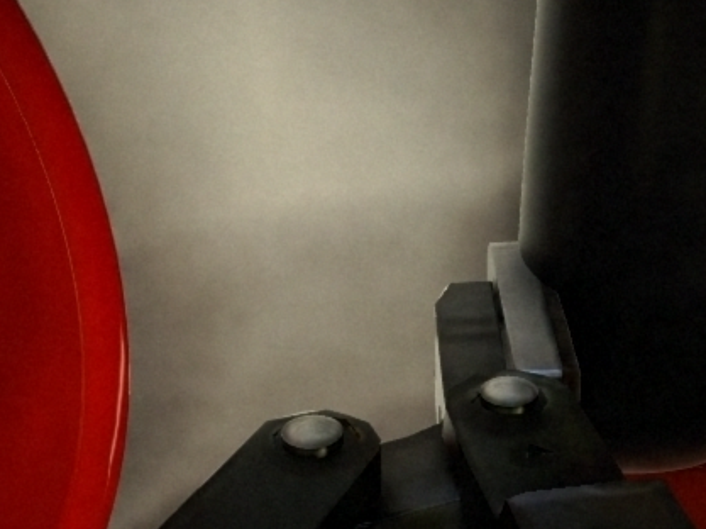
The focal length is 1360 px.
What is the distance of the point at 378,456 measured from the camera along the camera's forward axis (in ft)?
0.39

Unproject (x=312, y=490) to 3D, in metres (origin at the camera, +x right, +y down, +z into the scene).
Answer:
(-0.003, 0.019, 0.113)

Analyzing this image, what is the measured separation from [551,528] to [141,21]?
0.11 meters

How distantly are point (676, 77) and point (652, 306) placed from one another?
25mm

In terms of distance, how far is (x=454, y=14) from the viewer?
0.19 meters

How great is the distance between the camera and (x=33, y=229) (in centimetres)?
16.9

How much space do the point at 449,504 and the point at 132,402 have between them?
10.4cm

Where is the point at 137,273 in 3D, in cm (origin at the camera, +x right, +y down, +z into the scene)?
(-3.2, 0.1, 20.5)

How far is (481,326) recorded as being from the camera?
0.495 feet

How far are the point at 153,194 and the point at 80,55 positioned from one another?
2.3cm

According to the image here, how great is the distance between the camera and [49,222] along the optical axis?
0.16m

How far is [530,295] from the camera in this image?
14.9 centimetres

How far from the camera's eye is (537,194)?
0.15 m

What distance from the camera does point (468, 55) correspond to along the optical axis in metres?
0.19

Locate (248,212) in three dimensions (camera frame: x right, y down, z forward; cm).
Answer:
(-1.5, -0.8, 20.1)

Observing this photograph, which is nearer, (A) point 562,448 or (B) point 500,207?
(A) point 562,448

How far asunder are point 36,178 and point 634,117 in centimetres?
6.8

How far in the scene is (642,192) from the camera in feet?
0.46

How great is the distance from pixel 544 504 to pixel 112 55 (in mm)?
113
